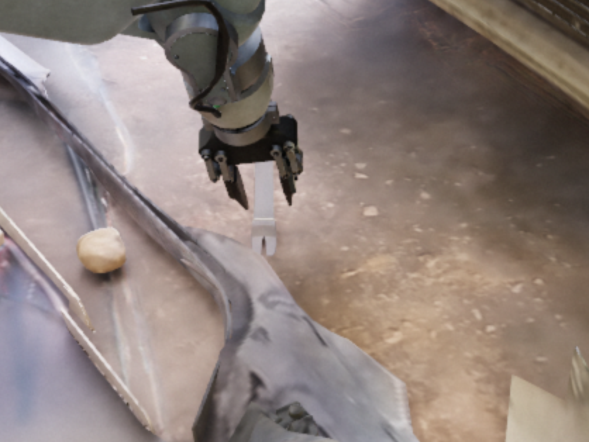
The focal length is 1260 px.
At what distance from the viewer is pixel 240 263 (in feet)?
3.886

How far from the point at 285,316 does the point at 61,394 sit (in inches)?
8.23

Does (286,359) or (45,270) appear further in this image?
(45,270)

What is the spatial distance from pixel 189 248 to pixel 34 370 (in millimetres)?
201

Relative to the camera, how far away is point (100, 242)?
1.253 meters

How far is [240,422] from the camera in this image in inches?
41.34

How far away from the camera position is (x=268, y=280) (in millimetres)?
1166

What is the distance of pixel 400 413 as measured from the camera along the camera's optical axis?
1082 mm

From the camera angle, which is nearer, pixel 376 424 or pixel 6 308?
pixel 376 424

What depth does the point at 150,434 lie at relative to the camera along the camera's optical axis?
1066mm

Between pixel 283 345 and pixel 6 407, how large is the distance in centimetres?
24.4

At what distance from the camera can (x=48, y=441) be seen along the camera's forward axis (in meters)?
1.056

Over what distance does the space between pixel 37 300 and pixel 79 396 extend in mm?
123

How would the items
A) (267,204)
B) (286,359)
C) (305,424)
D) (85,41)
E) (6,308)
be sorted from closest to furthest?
1. (85,41)
2. (305,424)
3. (286,359)
4. (6,308)
5. (267,204)

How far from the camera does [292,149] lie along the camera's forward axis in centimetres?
115.3

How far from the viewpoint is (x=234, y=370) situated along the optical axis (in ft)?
3.570

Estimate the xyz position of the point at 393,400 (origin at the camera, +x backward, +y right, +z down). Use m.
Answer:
(-1.094, 0.087, 0.157)

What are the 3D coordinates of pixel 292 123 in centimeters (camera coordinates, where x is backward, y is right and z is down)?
(-115.7, -0.2, -9.0)

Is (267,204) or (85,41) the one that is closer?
(85,41)

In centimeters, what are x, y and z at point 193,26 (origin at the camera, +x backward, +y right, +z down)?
(-95.3, -7.6, -14.8)

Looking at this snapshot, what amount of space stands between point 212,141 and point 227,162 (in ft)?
0.110

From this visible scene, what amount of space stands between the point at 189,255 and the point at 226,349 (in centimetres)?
14.7

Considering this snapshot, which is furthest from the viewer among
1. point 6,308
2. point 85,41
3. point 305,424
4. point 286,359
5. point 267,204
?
point 267,204
